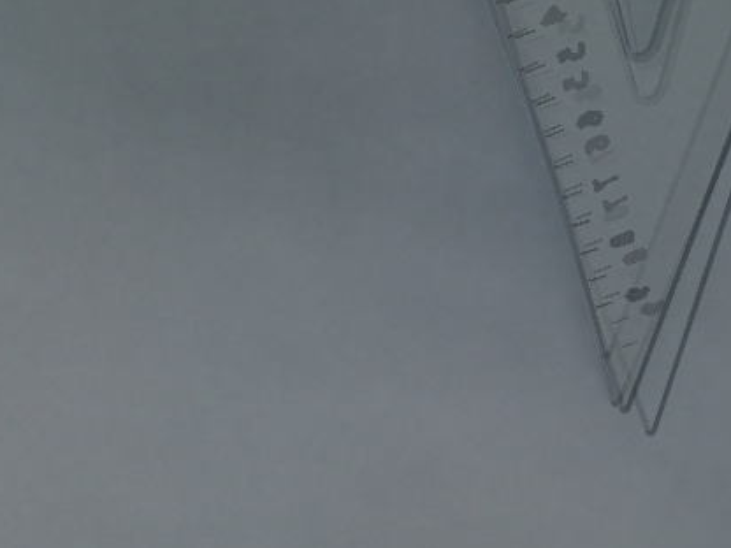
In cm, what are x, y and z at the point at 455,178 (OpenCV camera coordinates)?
(1.4, -1.5, 13.5)

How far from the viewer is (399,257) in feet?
0.464

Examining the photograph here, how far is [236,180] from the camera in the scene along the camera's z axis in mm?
134

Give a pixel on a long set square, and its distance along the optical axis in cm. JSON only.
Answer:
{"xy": [619, 197], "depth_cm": 12.9}

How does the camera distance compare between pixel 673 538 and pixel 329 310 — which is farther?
pixel 673 538

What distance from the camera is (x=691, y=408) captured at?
0.157m

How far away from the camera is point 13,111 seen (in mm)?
128

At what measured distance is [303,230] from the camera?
0.455ft

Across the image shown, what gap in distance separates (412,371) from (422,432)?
1.4 cm

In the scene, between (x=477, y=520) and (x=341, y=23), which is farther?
(x=477, y=520)

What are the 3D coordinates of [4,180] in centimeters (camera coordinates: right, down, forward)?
(-5.8, -1.5, 13.3)

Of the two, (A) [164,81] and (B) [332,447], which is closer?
(A) [164,81]

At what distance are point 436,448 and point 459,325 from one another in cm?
2.7

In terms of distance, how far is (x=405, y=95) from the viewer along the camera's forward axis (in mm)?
129

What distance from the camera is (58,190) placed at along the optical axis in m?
0.134

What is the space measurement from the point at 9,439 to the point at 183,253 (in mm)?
54

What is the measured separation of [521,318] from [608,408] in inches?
1.00

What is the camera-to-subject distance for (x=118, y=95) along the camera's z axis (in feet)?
0.419
